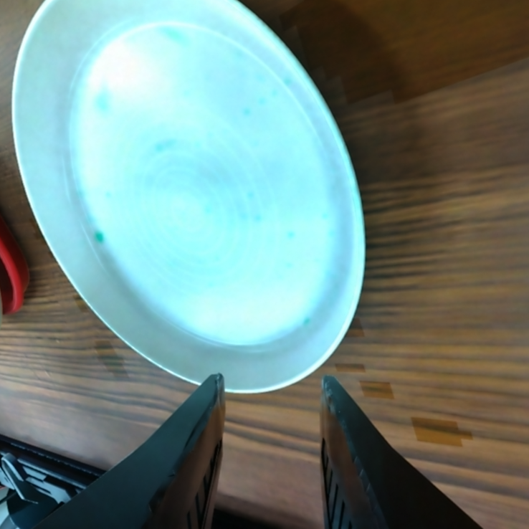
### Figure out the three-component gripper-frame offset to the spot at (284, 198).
Right 0.004 metres, up 0.035 metres, forward 0.068 metres

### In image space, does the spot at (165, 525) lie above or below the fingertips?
Below

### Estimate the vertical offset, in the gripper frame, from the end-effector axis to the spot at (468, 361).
Down 0.025 metres

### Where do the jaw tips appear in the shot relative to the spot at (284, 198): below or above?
Below

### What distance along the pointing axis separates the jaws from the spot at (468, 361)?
Around 0.039 metres

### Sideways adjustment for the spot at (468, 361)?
Right 0.077 metres

